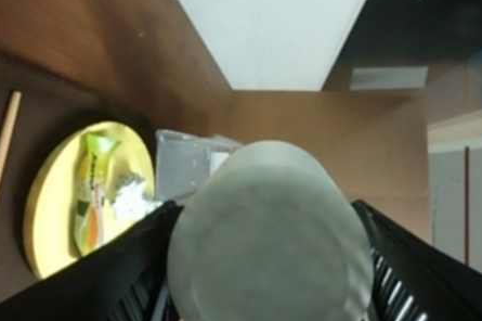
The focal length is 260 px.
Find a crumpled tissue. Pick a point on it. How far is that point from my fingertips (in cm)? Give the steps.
Where the fingertips would meet: at (268, 214), depth ≈ 9.8 cm
Crumpled tissue: at (137, 202), depth ≈ 32.8 cm
Forward = object depth - fingertip depth = 32.8 - 9.8 = 23.0 cm
Right of the fingertips ≈ -15.6 cm
Down from the fingertips ≈ 4.2 cm
Total distance = √(forward² + right² + down²) = √(23.0² + (-15.6)² + 4.2²) = 28.1 cm
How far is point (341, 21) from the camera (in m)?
0.556
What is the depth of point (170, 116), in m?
0.491
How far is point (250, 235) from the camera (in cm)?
6.7
